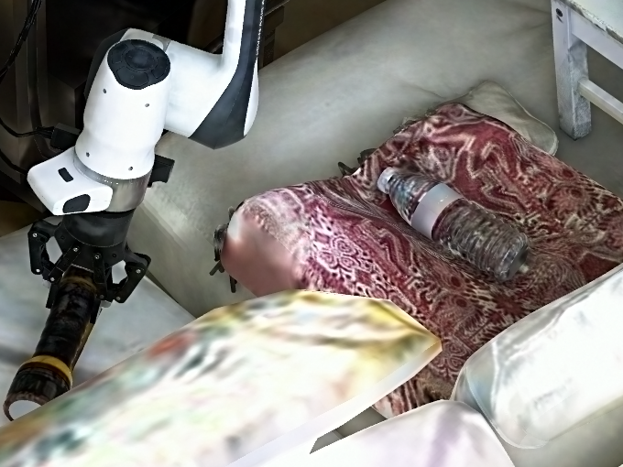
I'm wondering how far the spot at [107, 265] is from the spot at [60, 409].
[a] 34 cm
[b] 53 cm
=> b
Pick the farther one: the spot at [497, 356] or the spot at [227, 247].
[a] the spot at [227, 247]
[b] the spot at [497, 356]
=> a
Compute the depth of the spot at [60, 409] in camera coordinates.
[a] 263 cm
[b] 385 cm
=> a
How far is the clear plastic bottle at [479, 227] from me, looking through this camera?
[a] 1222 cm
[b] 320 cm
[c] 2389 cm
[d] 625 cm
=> b
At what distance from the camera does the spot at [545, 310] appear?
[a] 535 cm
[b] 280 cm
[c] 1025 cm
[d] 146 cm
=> b
